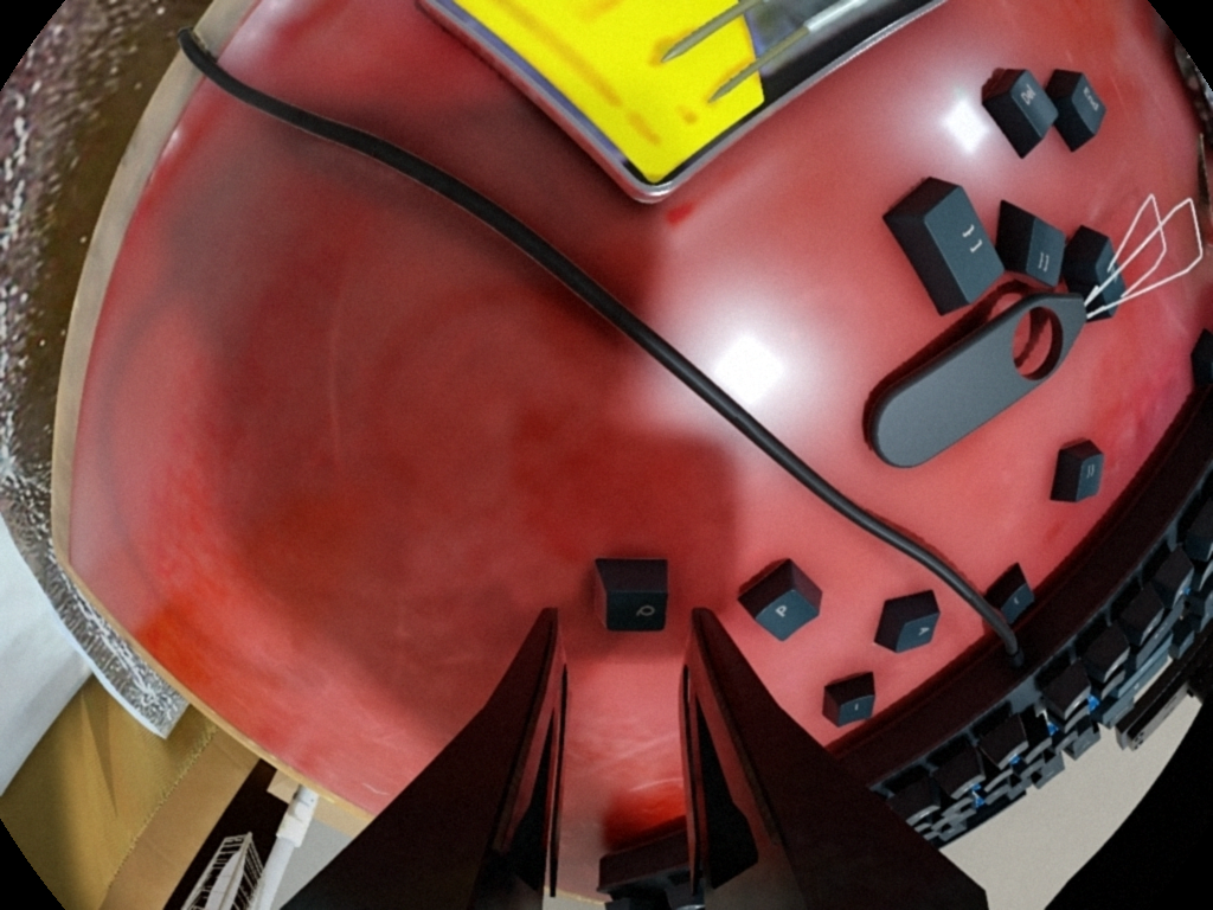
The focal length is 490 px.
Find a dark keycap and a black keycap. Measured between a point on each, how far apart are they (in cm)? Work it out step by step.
Dark keycap: pixel (640, 582), depth ≈ 11.1 cm
Black keycap: pixel (780, 589), depth ≈ 11.2 cm
Offset across the image ≈ 3.5 cm
Depth offset = 11.2 - 11.1 = 0.1 cm
Distance = √(offset across the image² + depth offset²) = √(3.5² + 0.1²) = 3.5 cm
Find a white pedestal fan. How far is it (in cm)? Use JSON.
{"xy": [301, 821], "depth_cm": 51.3}
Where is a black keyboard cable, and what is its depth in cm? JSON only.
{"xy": [840, 502], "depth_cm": 10.6}
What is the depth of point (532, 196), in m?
0.09
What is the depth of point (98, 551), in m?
0.13
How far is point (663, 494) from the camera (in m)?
0.11
